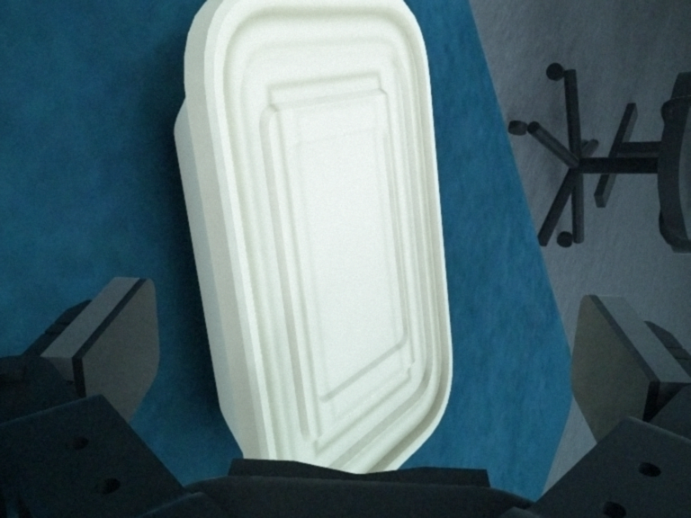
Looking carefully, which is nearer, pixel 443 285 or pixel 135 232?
pixel 135 232

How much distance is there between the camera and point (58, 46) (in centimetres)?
20.8

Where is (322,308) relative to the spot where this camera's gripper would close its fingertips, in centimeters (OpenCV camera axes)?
(-1.2, 0.5, 9.7)

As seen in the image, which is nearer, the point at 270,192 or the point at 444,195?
the point at 270,192

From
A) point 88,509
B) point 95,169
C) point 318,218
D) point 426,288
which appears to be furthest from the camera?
point 426,288

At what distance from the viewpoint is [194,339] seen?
0.849 feet

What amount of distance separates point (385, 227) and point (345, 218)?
0.027 meters

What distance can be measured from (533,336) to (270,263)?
0.348m

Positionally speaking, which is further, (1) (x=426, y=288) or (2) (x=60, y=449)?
(1) (x=426, y=288)

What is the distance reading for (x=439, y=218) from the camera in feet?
0.998

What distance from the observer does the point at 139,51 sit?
0.757ft

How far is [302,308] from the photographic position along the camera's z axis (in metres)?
0.238

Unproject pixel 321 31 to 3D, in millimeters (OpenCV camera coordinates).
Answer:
(-8, -75, 236)

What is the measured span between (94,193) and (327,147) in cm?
7.7

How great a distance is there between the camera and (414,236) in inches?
11.77

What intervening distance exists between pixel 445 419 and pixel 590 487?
360mm

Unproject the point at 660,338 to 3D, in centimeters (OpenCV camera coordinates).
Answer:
(5.7, 1.4, 13.0)

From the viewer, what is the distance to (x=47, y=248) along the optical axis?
209 millimetres

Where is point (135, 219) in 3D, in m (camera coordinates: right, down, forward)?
(-0.068, -0.013, 0.234)

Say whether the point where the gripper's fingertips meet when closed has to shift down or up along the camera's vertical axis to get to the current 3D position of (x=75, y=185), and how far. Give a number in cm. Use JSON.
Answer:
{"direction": "up", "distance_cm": 3.4}

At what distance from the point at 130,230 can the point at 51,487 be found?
0.556 feet

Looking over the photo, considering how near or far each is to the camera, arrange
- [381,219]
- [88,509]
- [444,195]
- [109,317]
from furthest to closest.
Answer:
[444,195]
[381,219]
[109,317]
[88,509]

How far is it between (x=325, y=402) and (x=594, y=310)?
13.6 cm

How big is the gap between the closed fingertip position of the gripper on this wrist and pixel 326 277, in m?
0.098

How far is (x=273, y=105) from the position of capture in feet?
0.730

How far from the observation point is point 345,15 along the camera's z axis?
0.246 m

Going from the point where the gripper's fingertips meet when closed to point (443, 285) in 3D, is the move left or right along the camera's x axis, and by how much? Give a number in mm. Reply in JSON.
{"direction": "right", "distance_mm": 38}
